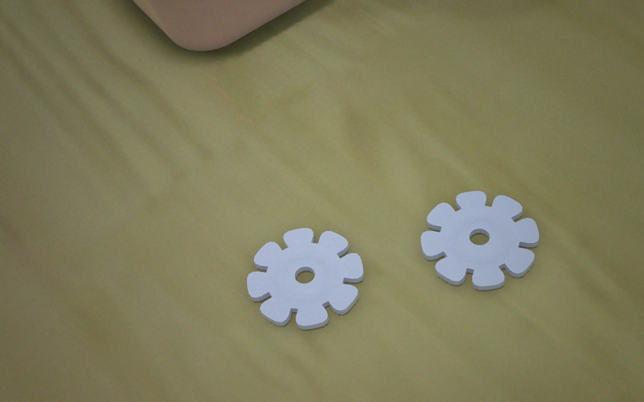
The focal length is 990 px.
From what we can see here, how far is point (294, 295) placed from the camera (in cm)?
26.6

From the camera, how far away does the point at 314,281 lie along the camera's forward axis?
26.7 centimetres

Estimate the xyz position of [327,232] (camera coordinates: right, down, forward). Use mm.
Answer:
(2, 9, 277)

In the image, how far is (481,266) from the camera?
0.264 metres

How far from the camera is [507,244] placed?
10.55 inches

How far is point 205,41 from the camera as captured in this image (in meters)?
0.326

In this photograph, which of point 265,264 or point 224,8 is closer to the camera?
point 265,264

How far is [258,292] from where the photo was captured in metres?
0.267

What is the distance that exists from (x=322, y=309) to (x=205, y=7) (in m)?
0.109

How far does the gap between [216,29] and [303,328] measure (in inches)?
4.42

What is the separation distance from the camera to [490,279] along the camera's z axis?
261 mm

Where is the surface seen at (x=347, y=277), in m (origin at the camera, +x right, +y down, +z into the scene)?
(0.007, 0.021, 0.267)

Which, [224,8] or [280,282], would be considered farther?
[224,8]

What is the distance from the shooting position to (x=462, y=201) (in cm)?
27.8

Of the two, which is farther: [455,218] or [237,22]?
[237,22]
